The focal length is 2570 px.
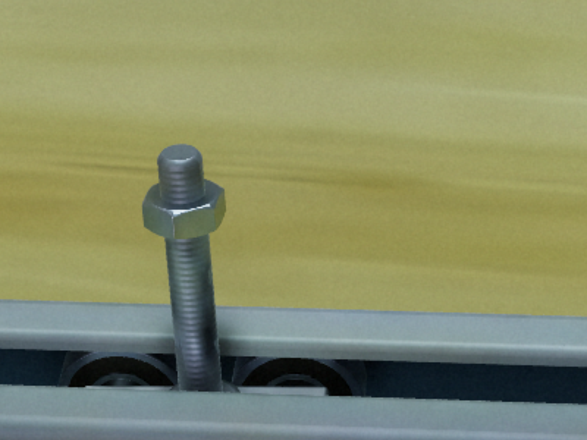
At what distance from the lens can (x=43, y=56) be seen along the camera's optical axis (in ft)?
2.808

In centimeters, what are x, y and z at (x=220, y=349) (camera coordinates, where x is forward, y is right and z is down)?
(66.0, -1.9, 3.3)

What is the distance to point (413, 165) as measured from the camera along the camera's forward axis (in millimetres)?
790

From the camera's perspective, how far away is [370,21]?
86.0 cm

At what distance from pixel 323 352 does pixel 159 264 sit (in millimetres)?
114

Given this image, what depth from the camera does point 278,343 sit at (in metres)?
0.657

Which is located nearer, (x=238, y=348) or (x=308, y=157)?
(x=238, y=348)

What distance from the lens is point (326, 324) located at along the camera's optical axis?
2.168 feet

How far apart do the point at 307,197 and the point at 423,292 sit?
0.060m

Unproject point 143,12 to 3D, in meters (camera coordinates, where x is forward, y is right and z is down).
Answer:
(0.875, -0.051, -0.071)

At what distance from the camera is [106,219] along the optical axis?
2.552ft

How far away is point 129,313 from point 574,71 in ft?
0.715

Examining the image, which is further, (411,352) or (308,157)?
(308,157)

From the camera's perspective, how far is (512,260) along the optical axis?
0.747 m

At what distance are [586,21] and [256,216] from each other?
0.486ft

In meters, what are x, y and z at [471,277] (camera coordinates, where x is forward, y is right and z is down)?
(0.742, 0.051, 0.017)

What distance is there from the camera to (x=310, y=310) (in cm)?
66.6

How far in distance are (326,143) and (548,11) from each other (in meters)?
0.103

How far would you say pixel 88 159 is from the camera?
2.640ft

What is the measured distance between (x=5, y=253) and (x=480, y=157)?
14.8cm
